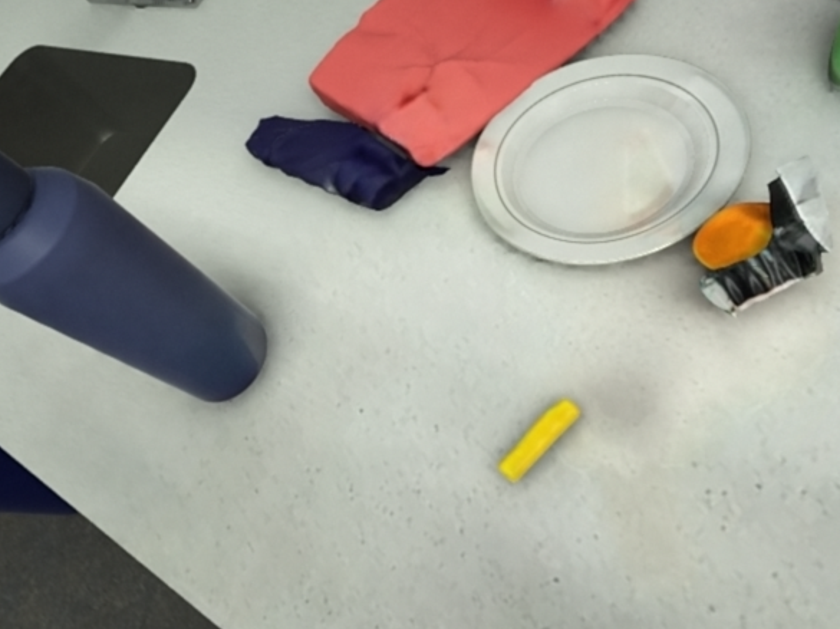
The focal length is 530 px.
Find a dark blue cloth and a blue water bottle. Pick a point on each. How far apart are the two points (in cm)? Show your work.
Dark blue cloth: at (325, 165), depth: about 39.9 cm
Blue water bottle: at (104, 264), depth: about 24.6 cm
Offset in the image plane: about 12.8 cm
Depth offset = 39.9 - 24.6 = 15.3 cm
Distance = sqrt(offset in the image plane^2 + depth offset^2) = sqrt(12.8^2 + 15.3^2) = 19.9 cm
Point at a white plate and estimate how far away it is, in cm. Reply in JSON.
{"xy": [646, 154], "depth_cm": 33.2}
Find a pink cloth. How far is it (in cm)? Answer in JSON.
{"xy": [490, 25], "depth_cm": 39.0}
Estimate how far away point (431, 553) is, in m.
0.284
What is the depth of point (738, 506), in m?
0.248
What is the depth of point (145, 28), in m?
0.612
